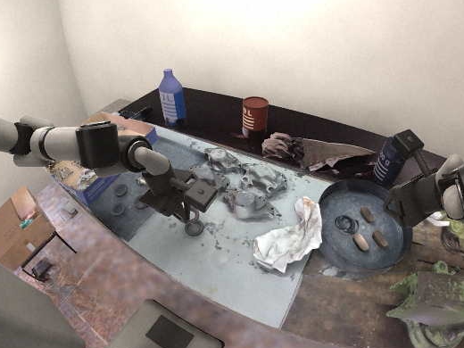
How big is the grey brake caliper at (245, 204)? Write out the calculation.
Actual size ~ 12.2 cm
Opposite edges: (226, 198), (274, 214)
Size in pixels = sqrt((274 - 226)**2 + (214 - 198)**2) = 51 px
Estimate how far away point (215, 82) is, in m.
1.057
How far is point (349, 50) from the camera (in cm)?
68.0
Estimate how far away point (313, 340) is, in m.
0.269
